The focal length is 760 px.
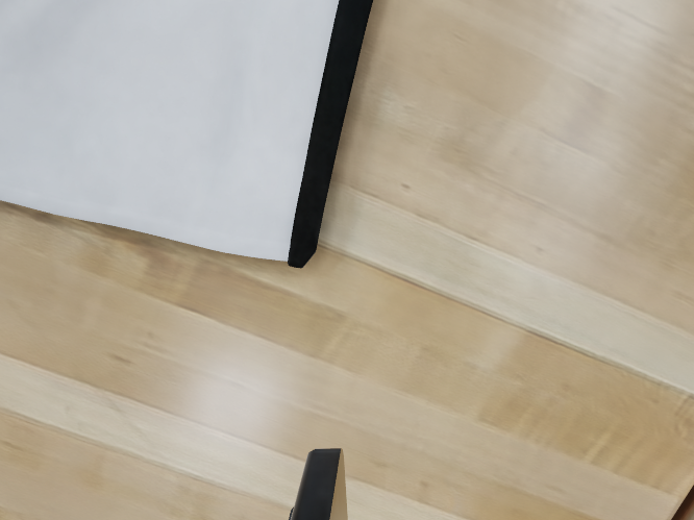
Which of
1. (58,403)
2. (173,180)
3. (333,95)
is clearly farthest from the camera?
(58,403)

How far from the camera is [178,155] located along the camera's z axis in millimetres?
318

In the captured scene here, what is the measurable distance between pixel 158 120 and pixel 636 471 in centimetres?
27.1

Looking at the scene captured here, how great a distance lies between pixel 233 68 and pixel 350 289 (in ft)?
0.34

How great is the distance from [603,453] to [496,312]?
92 mm

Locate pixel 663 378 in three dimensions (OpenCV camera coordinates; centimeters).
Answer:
(14.8, 5.5, 34.3)

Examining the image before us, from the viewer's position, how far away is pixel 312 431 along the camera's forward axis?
35.8 cm

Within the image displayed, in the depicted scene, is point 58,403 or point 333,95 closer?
point 333,95

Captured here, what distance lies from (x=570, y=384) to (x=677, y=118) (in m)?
0.13

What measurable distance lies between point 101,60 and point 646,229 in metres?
0.23

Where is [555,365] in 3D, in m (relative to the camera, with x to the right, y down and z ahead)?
(0.097, 0.049, 0.343)

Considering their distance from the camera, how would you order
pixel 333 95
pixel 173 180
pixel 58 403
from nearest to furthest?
pixel 333 95
pixel 173 180
pixel 58 403

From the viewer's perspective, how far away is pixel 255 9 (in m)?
0.30

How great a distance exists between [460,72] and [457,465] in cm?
18.2

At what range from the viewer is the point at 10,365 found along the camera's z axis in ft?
1.16

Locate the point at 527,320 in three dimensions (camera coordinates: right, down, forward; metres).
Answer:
(0.082, 0.027, 0.338)

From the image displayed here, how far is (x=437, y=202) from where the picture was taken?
0.33 metres

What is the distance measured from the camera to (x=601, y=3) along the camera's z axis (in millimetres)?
300

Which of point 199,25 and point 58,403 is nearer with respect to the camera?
point 199,25

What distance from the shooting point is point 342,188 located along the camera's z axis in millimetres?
325

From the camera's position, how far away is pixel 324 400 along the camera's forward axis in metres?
0.35

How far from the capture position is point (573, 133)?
12.37 inches
